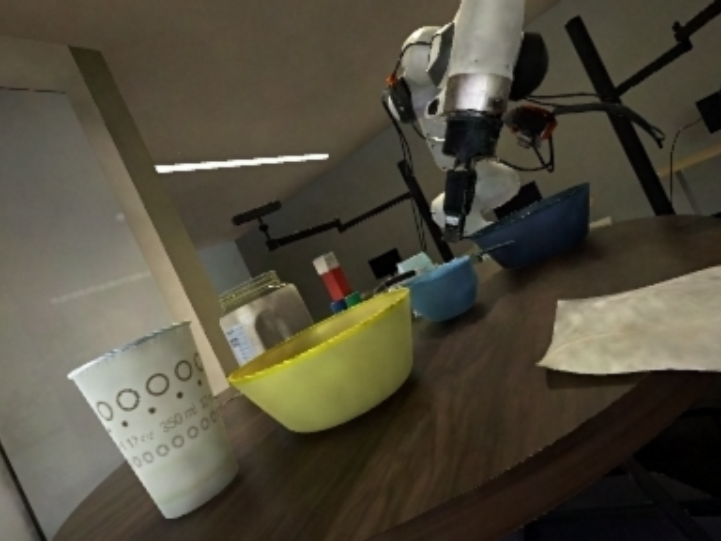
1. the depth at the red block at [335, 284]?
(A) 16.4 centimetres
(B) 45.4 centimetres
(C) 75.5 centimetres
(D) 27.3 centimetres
C
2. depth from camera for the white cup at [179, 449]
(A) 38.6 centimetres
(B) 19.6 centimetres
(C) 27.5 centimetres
C
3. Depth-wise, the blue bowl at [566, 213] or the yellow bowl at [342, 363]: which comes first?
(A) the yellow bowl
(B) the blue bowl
A
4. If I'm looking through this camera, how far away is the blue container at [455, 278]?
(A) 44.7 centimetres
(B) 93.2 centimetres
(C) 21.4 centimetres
A
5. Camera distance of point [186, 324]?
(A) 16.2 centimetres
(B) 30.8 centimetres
B
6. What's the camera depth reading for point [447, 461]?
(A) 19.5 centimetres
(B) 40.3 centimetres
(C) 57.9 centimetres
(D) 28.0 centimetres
A
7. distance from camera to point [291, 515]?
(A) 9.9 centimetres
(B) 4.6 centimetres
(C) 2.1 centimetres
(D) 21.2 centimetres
D
